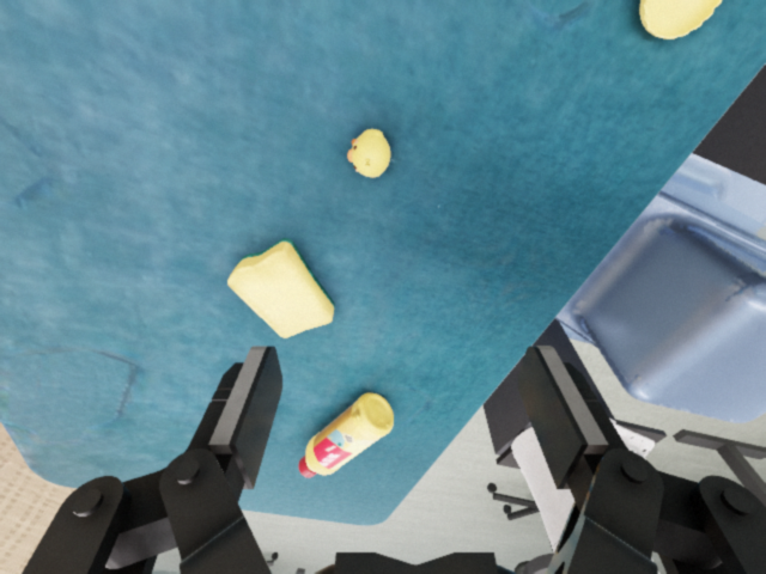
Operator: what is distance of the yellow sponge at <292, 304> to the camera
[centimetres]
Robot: 36.9 cm
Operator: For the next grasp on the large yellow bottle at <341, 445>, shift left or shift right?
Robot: left
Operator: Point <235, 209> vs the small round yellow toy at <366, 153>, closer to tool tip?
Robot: the small round yellow toy at <366, 153>
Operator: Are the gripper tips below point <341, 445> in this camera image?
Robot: no
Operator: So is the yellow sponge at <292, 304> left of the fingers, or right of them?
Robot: left
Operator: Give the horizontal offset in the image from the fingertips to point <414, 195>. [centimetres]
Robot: right by 2.3 cm
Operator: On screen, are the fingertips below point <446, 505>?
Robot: no
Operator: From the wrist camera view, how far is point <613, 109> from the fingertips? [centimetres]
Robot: 28.4 cm
